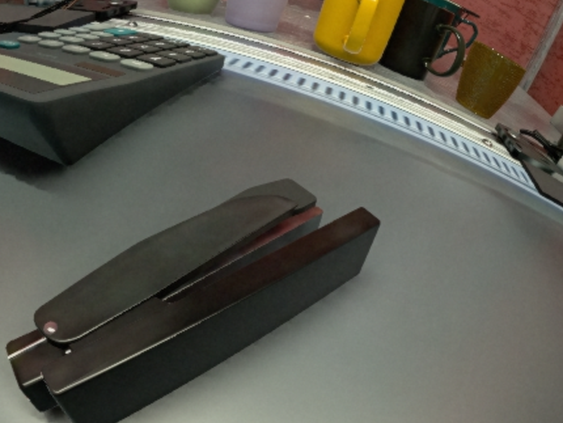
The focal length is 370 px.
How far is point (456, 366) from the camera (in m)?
0.114
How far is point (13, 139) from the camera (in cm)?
12.4
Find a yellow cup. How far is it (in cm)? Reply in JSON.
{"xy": [359, 37], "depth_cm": 29.6}
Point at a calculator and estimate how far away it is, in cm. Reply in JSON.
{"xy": [89, 80], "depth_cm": 12.6}
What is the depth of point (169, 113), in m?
0.180
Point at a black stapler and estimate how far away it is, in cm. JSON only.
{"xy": [172, 337], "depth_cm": 7.0}
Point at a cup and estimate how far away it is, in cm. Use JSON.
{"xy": [419, 36], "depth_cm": 35.8}
